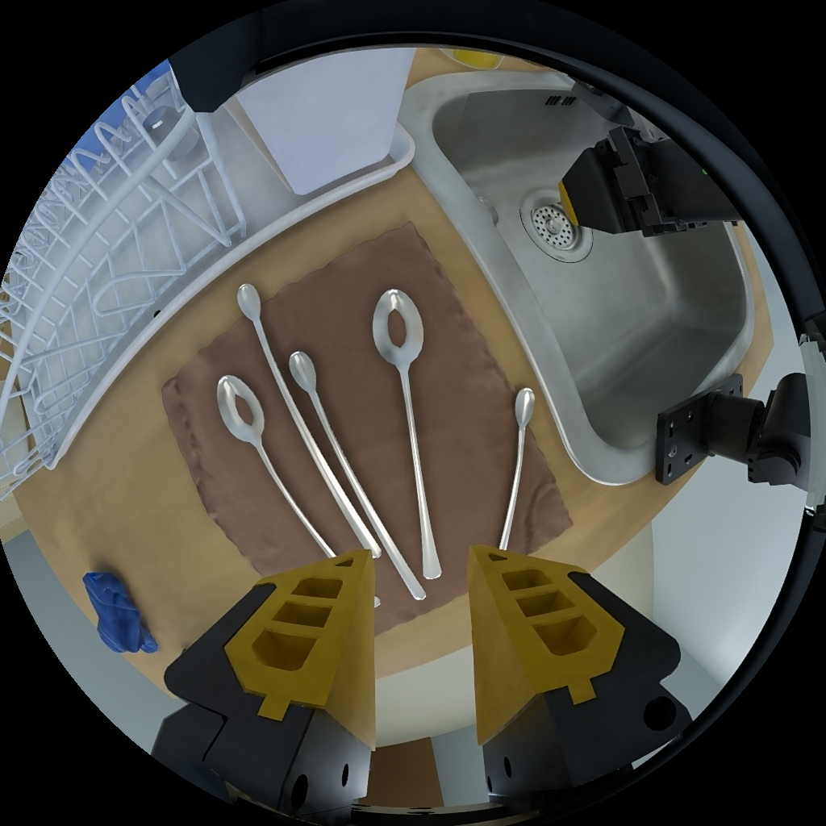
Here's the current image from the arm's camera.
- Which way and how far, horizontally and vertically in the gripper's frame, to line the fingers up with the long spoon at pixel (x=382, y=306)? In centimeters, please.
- left 1.9cm, up 7.5cm
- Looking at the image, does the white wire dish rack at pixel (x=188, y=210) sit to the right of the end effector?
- no
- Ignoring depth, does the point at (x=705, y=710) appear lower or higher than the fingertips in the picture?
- lower
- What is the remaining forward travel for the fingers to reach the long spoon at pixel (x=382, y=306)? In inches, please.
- roughly 4.1in
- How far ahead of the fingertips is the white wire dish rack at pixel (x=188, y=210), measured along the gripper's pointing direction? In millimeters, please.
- roughly 30mm
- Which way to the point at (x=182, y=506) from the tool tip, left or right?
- left
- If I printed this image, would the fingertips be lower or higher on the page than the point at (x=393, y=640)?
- higher
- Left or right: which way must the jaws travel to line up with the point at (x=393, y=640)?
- left
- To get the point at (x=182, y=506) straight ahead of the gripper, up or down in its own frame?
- down
